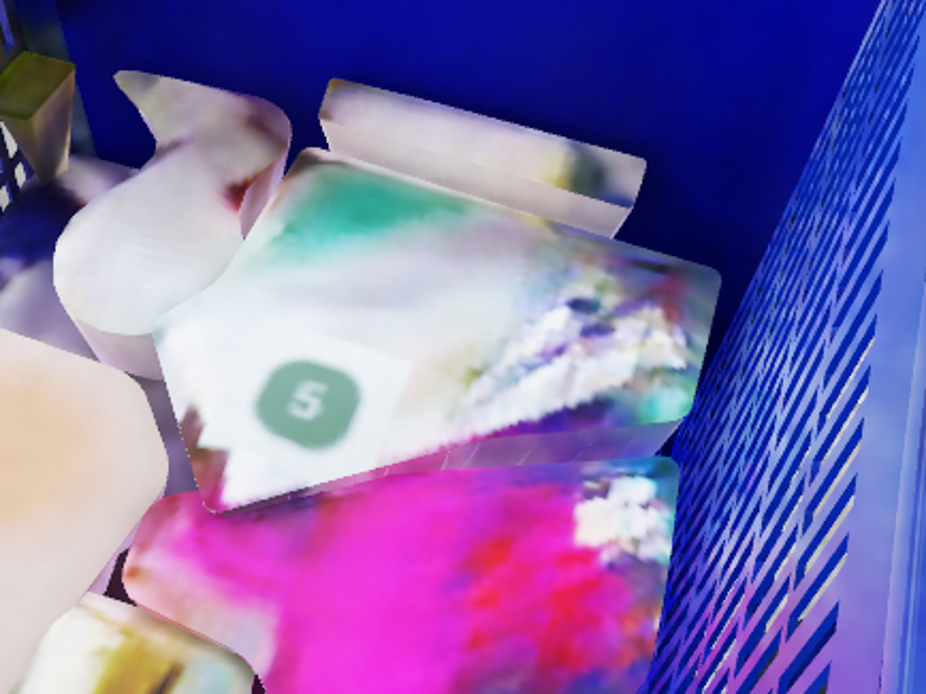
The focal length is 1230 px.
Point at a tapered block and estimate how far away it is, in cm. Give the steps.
Pixel: (28, 92)
Edge pixels: (13, 137), (74, 84)
Size in pixels = sqrt((74 - 13)**2 + (137 - 84)**2) = 81 px
Actual size ~ 4.0 cm
Depth = focal length * actual size / size in pixels = 1230 * 4.0 / 81 = 60.7 cm
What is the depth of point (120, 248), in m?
0.509
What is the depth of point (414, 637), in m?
0.431
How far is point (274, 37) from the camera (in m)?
0.574
